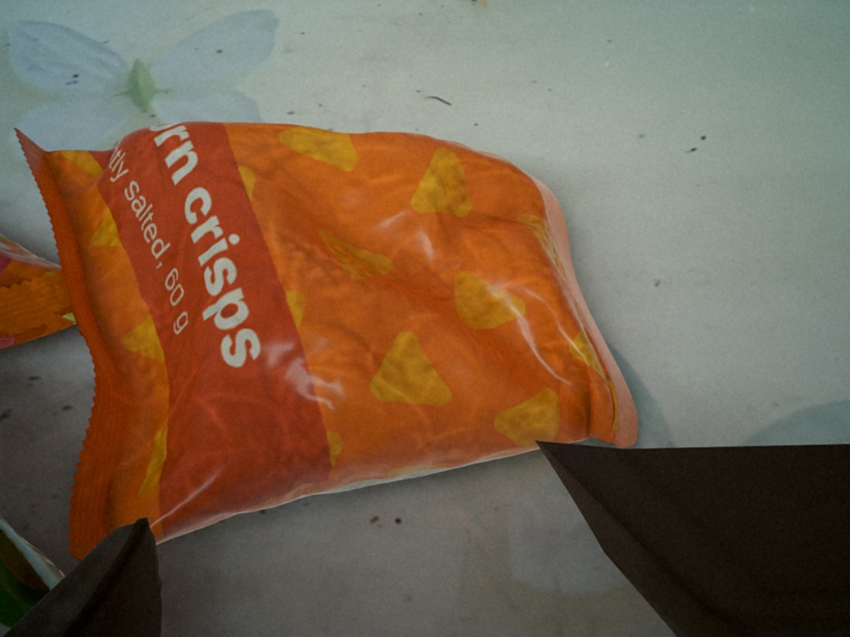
<question>What lateral correction lines the TCP up with the surface at [147, 192]? Answer in a sentence.</question>
<answer>It comes to 8.3cm to the left.</answer>
<question>fingers to the orange snack bag at [386, 275] how far
Tell me briefly.</question>
<answer>Close to 12.1cm.</answer>
<question>From the wrist camera view, how far is the surface at [252, 306] from the fingertips? Answer in a sentence.</question>
<answer>The fingertips are 10.9cm from the surface at [252, 306].</answer>
<question>How far ahead of the fingertips is the surface at [48, 8], measured along the gripper's pointing direction? Tell me briefly.</question>
<answer>The surface at [48, 8]: 29.1cm.</answer>
<question>The surface at [147, 192]: still ahead of the fingertips after they advance 7.3cm in the direction they face?</question>
<answer>yes</answer>
<question>left or right of the jaws: the surface at [48, 8]
Tell me briefly.</question>
<answer>Left, no doubt.</answer>
